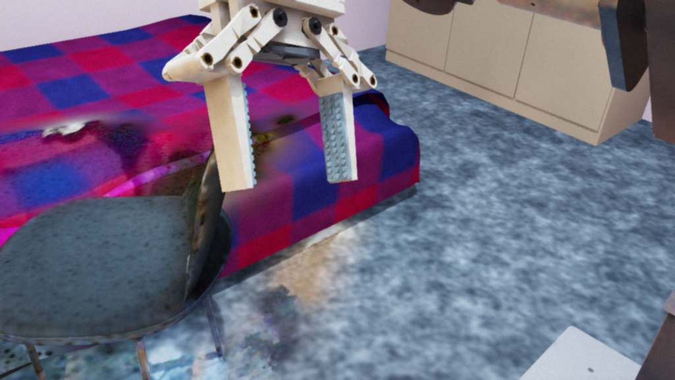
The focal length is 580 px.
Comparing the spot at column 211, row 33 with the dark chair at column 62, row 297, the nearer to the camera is the spot at column 211, row 33.
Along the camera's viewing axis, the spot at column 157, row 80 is 2.16 metres out.
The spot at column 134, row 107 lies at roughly 1.91 metres from the camera.
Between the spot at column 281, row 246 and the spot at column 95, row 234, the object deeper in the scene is the spot at column 281, row 246.
